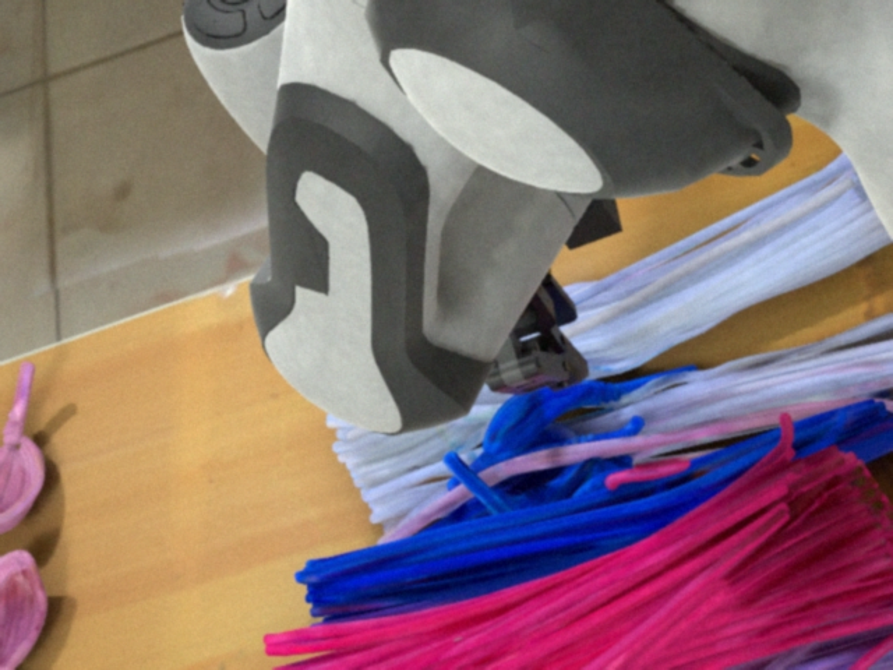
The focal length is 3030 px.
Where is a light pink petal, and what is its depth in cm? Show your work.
Pixel: (21, 486)
Edges: (22, 364), (22, 519)
Size in pixels = 519 - 364 = 155 px
Physical size ≈ 8.8 cm
Distance = focal length · physical size / size in pixels = 3030 · 8.8 / 155 = 172.0 cm
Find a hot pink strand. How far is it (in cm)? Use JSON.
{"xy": [671, 581], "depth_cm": 139.3}
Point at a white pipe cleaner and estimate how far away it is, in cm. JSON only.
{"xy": [832, 191], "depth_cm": 151.4}
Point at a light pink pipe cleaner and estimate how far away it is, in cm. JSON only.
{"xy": [749, 422], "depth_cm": 149.0}
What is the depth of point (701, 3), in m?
0.78
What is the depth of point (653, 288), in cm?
152.8
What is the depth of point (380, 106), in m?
1.00
